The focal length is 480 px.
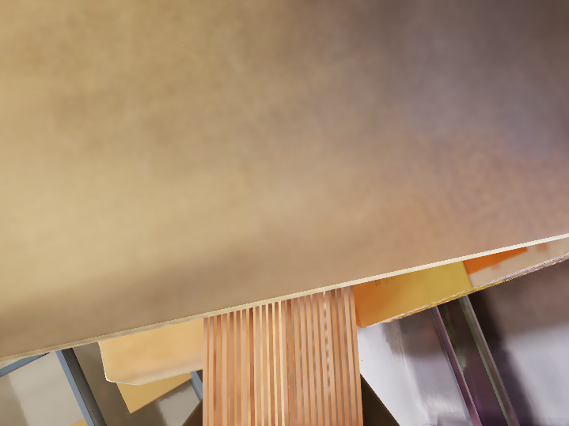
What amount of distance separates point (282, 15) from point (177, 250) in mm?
46

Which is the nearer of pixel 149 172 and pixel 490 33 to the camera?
pixel 149 172

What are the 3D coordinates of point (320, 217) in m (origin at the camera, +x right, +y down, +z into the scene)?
(0.005, 0.001, 0.072)

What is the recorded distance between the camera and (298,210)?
71 millimetres

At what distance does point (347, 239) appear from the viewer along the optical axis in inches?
2.82

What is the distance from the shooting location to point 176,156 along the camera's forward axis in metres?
0.070

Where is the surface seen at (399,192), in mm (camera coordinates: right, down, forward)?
(18, -3, 76)

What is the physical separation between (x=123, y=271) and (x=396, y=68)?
2.26 inches

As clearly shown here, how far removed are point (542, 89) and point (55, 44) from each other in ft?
0.282

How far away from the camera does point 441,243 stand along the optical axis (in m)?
0.075

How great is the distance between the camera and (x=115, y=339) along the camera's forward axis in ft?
0.831

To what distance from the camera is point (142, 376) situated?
0.250 meters

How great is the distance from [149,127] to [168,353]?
20.9 cm

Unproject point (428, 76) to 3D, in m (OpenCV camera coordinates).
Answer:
(0.026, -0.025, 0.087)

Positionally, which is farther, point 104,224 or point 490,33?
point 490,33

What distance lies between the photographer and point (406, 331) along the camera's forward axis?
0.754ft

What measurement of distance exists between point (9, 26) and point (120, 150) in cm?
2.6

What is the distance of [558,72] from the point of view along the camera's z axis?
0.311 feet

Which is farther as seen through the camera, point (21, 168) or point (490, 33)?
point (490, 33)

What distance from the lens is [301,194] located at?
0.072m
